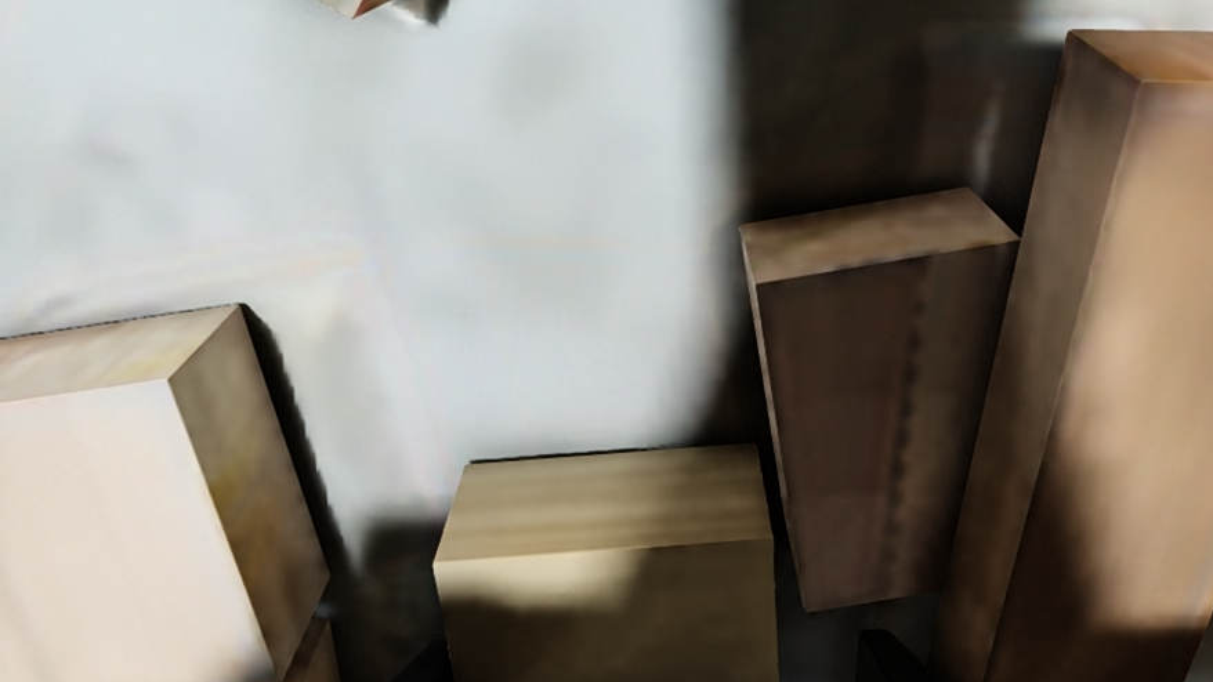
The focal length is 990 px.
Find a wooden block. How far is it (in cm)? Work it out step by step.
Location: (587, 559)
Endpoints: (439, 603), (775, 575)
Apparent span = √((775 - 439)² + (603 - 575)²) = 337 px
Actual span ≈ 3.0 cm
Distance = focal length × actual span / apparent span = 990 × 3.0 / 337 = 8.8 cm
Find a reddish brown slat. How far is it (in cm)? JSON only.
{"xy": [1112, 461], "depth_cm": 7.1}
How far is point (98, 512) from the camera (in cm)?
8.3
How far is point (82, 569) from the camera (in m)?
0.085
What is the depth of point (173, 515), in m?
0.084
